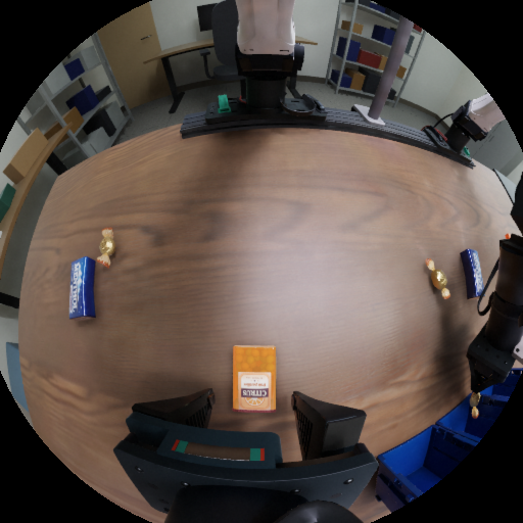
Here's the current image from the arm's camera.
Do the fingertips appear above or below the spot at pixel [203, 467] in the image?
above
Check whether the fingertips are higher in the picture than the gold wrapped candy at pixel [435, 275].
no
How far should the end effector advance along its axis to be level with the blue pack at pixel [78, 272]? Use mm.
29 mm
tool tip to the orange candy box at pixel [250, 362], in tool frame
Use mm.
2 mm left / 26 mm up / 18 mm forward
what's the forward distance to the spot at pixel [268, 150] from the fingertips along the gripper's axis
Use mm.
99 mm
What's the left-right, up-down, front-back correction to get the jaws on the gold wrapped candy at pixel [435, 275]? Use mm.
225 mm right / 97 mm up / 36 mm forward
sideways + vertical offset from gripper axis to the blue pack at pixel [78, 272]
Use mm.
223 mm left / 100 mm up
